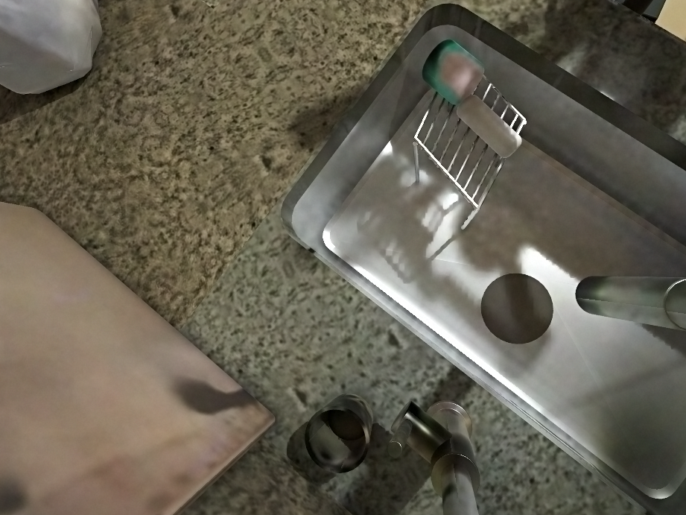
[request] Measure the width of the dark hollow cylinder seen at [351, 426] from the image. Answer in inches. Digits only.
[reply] 2.4
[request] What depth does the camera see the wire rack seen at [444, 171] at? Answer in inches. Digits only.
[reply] 18.1
